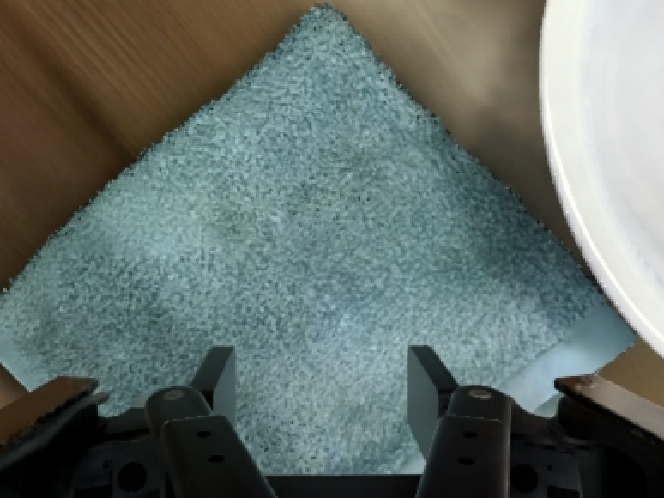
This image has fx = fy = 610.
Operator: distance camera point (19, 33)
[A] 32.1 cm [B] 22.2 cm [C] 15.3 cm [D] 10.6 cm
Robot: [B]
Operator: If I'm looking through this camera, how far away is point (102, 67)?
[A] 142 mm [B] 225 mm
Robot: [B]
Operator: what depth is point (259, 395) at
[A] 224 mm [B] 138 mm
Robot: [A]
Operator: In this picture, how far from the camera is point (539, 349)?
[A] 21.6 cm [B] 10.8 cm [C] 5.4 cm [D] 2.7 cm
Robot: [A]
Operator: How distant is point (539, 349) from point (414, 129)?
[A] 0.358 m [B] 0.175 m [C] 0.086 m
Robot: [C]
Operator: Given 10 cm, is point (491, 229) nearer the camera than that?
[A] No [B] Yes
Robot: [A]
